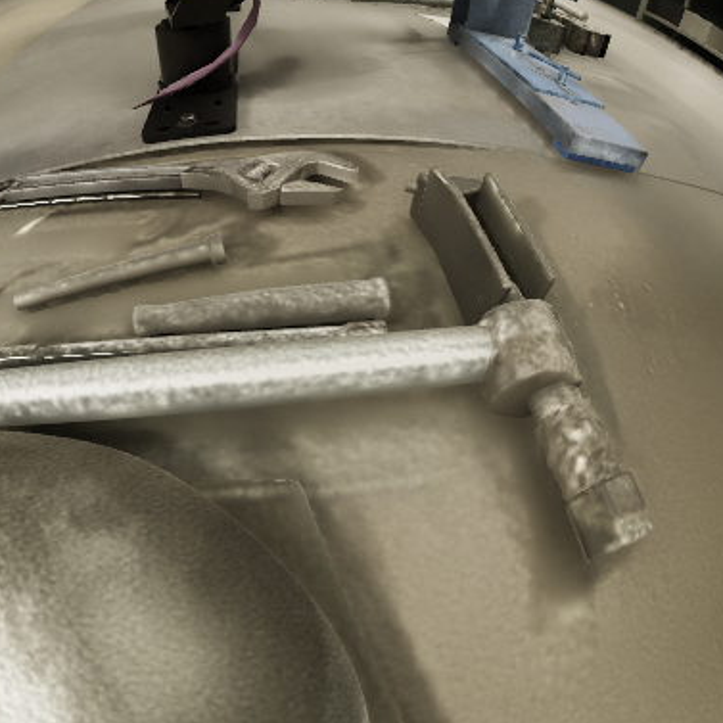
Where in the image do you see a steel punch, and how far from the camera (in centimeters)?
(349, 307), 18.7 centimeters

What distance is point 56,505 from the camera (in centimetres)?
9.7

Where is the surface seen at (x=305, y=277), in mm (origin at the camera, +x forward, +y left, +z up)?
(213, 27, 41)

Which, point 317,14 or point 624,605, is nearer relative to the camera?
point 624,605

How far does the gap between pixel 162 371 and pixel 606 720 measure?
217 millimetres

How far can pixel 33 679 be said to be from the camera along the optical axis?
65mm

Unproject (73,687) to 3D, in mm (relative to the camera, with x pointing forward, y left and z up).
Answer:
(66, 63, -75)

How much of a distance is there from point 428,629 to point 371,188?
0.778 feet

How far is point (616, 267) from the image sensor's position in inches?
10.09

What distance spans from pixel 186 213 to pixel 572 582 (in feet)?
0.865

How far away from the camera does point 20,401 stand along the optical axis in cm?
13.1

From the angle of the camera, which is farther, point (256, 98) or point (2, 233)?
point (256, 98)

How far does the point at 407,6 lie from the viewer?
630 mm

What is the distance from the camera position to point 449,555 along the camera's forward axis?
5.87 inches

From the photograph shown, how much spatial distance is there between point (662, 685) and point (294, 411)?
0.658 feet

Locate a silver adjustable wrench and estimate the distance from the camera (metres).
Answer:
(263,175), 0.240 metres

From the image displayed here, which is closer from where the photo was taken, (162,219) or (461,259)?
(461,259)

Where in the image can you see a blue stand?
(580,121)

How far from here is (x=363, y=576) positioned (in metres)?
0.141

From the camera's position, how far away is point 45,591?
0.077 meters
